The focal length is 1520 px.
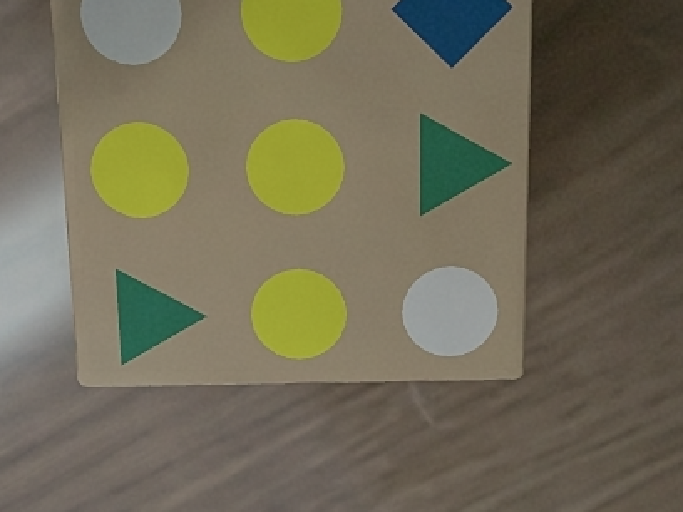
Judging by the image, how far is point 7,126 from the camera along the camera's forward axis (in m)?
0.237

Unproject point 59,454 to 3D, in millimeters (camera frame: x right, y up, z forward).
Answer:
(-47, -33, 253)

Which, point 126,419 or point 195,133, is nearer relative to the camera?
point 195,133

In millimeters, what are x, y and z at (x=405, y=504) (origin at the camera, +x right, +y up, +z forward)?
(11, -42, 257)

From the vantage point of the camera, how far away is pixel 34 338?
0.811 ft

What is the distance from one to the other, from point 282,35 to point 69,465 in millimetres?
106

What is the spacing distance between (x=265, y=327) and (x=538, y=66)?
73mm

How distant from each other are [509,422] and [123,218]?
0.308ft

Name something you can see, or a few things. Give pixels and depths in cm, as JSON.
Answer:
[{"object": "beige patterned cube", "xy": [235, 191], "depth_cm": 18.2}]

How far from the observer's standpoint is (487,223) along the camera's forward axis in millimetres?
184

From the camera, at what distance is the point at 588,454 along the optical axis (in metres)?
0.255

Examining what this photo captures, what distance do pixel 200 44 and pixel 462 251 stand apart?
0.133 feet

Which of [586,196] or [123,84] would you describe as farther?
[586,196]

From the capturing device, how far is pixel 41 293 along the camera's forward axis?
0.245m

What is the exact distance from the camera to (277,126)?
0.180 meters

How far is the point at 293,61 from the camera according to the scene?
178 mm

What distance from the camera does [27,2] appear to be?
231 millimetres
